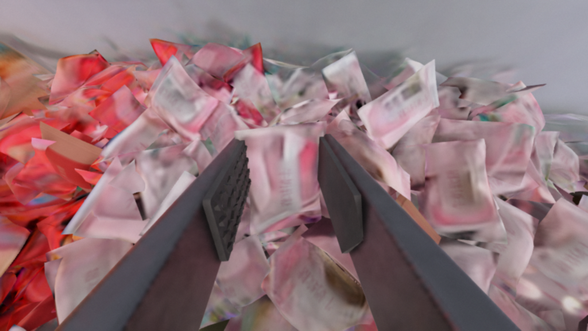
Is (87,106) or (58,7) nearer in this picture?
(87,106)

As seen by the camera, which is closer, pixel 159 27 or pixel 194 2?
pixel 194 2

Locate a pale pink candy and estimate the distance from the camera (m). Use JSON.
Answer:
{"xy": [296, 163], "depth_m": 0.087}

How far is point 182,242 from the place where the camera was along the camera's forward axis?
3.4cm

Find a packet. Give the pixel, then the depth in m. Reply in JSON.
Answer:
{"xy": [74, 156], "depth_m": 0.117}

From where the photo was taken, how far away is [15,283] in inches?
5.30

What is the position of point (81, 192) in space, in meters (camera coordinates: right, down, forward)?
(-0.191, 0.024, 0.154)

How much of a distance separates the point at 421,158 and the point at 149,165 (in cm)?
18.2

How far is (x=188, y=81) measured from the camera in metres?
0.120

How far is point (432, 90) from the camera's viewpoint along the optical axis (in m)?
0.132

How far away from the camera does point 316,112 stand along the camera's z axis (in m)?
0.117

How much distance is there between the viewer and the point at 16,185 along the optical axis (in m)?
0.130

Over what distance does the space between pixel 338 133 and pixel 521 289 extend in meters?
0.154

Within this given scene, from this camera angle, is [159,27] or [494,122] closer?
[494,122]

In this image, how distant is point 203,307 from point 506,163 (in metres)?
0.190

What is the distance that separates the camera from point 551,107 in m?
0.210

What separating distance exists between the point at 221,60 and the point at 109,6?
0.527 ft

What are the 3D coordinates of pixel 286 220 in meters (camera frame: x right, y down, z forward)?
(-0.005, 0.034, 0.106)

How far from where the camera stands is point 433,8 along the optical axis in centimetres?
14.5
